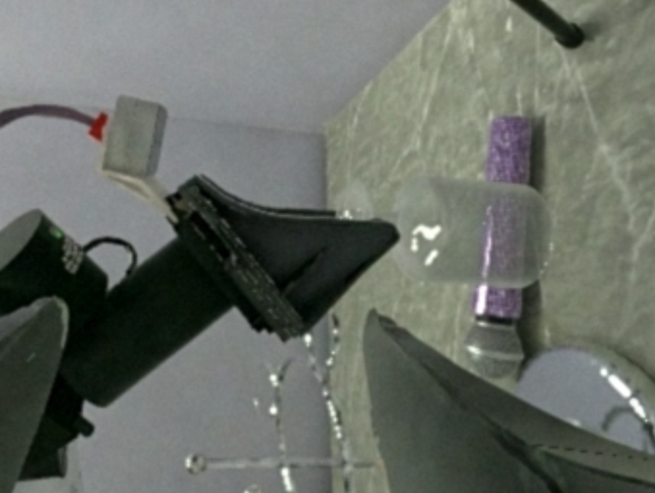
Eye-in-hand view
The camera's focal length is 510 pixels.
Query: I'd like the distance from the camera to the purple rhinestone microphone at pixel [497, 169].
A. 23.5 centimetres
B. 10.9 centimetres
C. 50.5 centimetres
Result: C.
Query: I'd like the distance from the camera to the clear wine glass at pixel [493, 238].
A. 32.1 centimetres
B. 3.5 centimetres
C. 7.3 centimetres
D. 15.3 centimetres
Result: A.
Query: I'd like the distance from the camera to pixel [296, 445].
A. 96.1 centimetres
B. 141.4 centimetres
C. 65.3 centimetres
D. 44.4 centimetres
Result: A.
